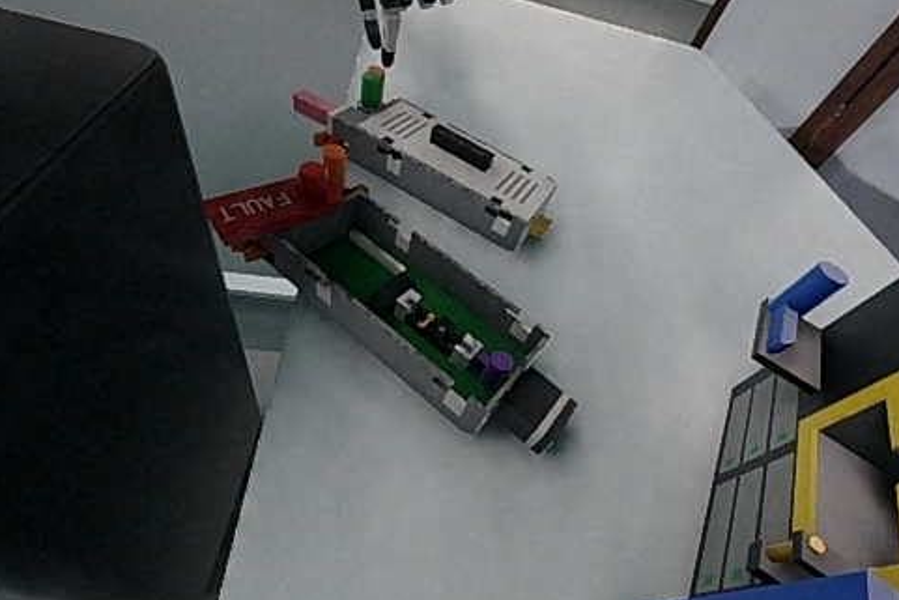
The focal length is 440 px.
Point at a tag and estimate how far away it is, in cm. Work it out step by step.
Position in the image: (251, 206)
Edge pixels: (211, 224), (341, 191)
Size in pixels = sqrt((341 - 211)**2 + (224 - 191)**2) = 134 px
Real size ~ 7.3 cm
Distance from the camera = focal length * real size / size in pixels = 440 * 7.3 / 134 = 24.0 cm
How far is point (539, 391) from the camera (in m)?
0.236
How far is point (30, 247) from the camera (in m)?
0.277
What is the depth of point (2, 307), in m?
0.263
